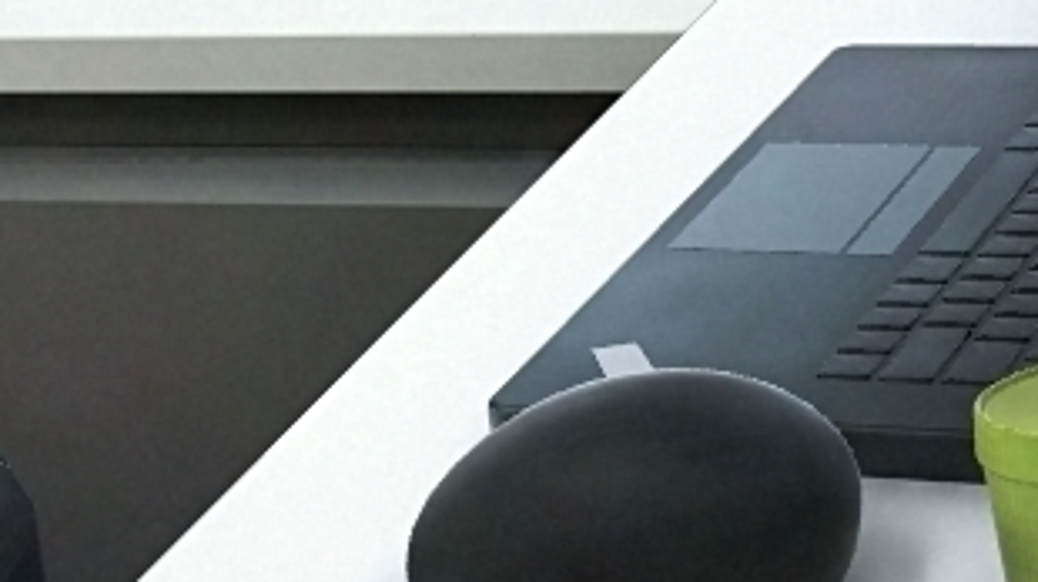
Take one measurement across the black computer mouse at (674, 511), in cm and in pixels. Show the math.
Real size ~ 12.0 cm
Edge pixels: (422, 511), (859, 511)
Size in the image = 859 - 422 = 437 px
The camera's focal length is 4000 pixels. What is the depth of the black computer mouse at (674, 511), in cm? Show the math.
Distance = focal length * real size / size in the image = 4000 * 12.0 / 437 = 109.8 cm
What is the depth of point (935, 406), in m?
1.153
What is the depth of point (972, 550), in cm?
110.1
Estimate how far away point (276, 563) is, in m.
1.166
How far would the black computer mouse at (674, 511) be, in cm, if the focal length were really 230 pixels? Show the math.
Distance = focal length * real size / size in the image = 230 * 12.0 / 437 = 6.3 cm
